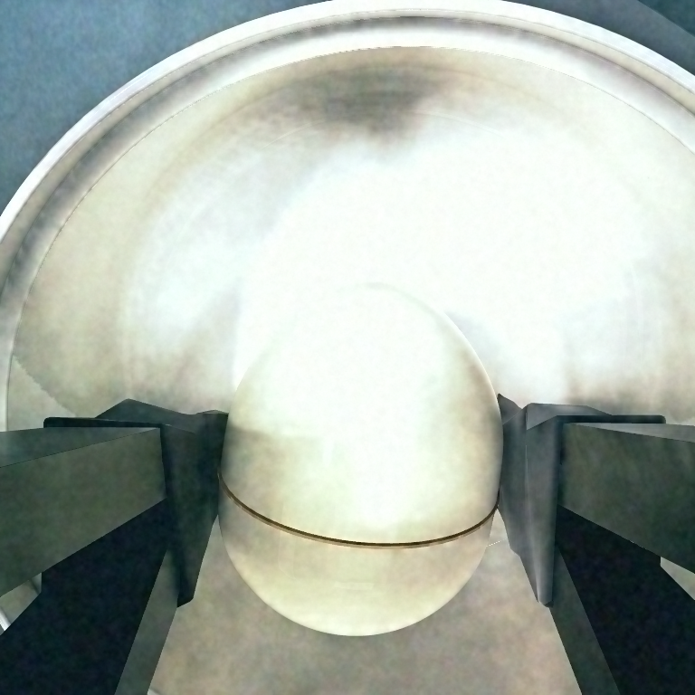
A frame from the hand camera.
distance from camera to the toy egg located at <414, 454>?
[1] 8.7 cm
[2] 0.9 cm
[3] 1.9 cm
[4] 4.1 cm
1
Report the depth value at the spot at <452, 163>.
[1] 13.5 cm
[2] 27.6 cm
1
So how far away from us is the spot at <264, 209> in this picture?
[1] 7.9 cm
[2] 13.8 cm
2
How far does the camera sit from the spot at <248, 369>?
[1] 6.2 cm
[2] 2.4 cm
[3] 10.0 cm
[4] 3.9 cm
3
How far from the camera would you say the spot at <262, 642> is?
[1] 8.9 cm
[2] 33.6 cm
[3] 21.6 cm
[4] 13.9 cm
4
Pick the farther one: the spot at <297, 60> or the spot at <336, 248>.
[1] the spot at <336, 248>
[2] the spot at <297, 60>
1
